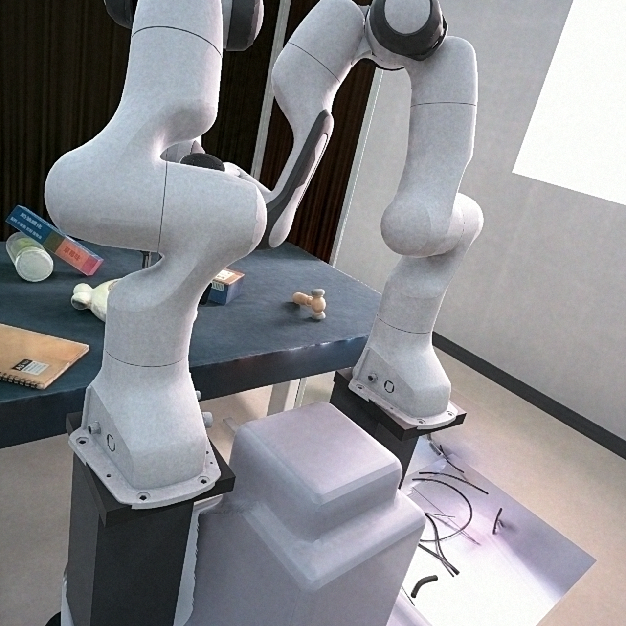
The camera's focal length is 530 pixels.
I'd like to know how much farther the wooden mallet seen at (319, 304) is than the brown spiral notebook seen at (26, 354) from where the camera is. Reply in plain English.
by 40.7 centimeters
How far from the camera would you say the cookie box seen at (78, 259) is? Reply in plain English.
123.1 centimeters.
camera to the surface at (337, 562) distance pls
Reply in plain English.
It's about 71.6 centimeters away.
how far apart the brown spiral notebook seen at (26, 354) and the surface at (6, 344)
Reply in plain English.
~5.0 centimeters
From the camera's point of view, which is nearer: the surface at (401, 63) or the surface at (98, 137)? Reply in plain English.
Closer: the surface at (98, 137)
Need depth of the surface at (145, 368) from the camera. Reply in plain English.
It's roughly 67.4 centimeters from the lens.
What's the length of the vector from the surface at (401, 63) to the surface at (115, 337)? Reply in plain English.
Looks like 62.8 centimeters.
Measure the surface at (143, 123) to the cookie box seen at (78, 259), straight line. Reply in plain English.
That's roughly 73.6 centimeters.
